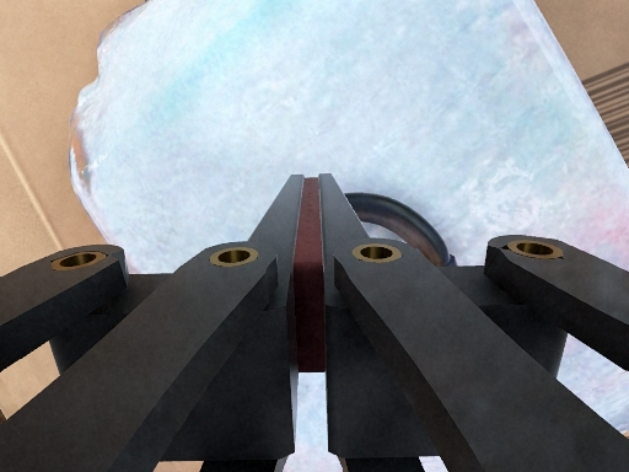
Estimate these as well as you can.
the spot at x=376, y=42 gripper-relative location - 0.03 metres to the right, 0.06 metres up, 0.05 metres forward
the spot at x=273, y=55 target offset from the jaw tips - 0.02 metres to the left, 0.05 metres up, 0.06 metres forward
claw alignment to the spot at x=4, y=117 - 0.23 metres to the left, 0.02 metres up
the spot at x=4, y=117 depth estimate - 0.27 metres
